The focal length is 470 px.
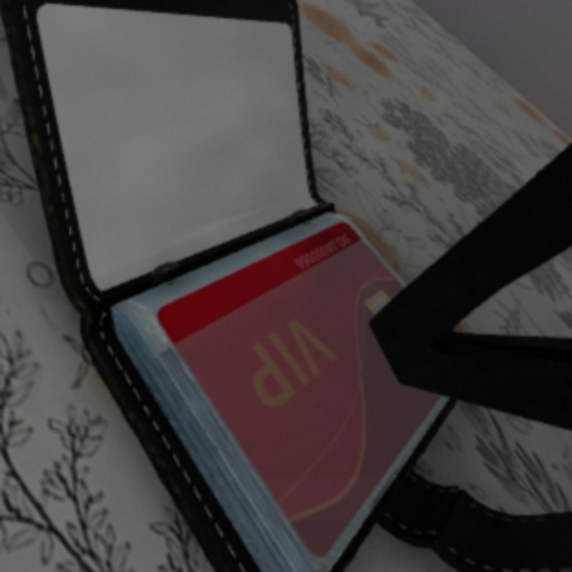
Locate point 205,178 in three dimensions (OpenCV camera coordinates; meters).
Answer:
(-0.025, -0.032, 0.125)

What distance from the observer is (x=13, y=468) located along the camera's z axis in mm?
78

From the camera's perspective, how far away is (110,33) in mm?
93

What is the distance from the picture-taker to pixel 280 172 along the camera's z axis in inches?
6.10

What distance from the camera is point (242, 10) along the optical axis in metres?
0.130

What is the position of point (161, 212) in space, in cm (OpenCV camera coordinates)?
(-3.4, -2.0, 11.3)

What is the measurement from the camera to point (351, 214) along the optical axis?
200 millimetres

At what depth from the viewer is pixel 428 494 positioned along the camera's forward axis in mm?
136

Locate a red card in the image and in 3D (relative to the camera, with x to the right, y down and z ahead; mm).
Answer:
(220, 295), at (-19, 0, 110)

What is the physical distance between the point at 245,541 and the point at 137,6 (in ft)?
0.386

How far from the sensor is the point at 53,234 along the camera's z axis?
0.292 feet

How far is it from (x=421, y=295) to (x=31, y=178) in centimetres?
9.7

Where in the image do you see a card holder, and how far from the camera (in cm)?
[161,101], 10.9 cm

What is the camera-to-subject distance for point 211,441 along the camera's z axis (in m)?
0.091
